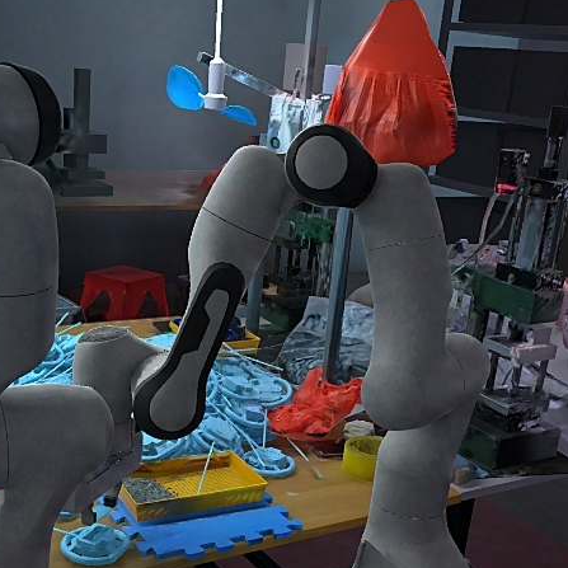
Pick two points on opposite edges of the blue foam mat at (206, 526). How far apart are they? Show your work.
True size ≈ 30.1 cm
Edges: (122, 529), (301, 523)
Apparent size = √((301 - 122)² + (529 - 523)²) = 179 px
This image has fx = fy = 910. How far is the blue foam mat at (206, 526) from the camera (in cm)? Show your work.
Distance from the camera = focal length · true size / apparent size = 910 · 30.1 / 179 = 153.0 cm
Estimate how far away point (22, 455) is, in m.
0.94
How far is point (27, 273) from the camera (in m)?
0.84
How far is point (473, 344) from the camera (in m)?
1.31
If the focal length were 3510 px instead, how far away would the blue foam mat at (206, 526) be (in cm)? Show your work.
Distance from the camera = focal length · true size / apparent size = 3510 · 30.1 / 179 = 590.2 cm
